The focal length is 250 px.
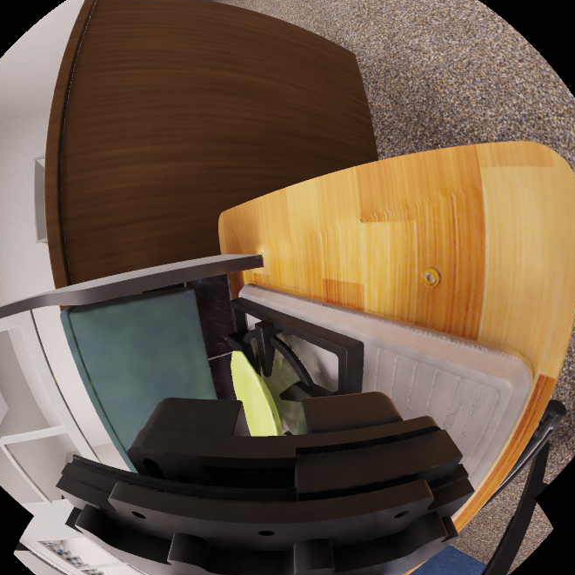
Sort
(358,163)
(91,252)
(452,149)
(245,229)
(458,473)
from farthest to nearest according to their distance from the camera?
(358,163)
(91,252)
(245,229)
(452,149)
(458,473)

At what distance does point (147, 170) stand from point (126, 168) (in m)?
0.034

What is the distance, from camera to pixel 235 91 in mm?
367

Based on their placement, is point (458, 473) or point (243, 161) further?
point (243, 161)

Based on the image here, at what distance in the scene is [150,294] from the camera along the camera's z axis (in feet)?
0.670

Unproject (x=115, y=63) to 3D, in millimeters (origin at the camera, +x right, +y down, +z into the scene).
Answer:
(-281, -389, 229)

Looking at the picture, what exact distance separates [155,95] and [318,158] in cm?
35.4

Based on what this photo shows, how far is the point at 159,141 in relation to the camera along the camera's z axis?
0.313m

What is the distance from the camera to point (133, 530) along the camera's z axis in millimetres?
24

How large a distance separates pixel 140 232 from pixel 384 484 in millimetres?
392

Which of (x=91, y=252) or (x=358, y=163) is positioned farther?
(x=358, y=163)

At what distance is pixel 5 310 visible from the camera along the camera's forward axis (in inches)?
4.60

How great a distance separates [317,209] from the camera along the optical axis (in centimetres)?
13.6

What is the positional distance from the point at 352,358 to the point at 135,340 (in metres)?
0.173

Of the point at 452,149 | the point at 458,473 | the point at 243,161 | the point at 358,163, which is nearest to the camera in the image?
the point at 458,473

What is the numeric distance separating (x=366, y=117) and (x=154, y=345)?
0.749 m

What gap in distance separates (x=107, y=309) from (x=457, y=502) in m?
0.221

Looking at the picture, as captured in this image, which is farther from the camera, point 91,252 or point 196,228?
point 196,228

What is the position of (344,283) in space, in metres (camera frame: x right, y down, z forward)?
(0.030, -0.002, 0.132)

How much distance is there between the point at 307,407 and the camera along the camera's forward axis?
4.6cm

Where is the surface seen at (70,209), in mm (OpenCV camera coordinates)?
(-308, -119, 252)

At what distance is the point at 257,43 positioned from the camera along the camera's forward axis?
0.368 m

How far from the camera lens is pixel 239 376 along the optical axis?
0.635 feet
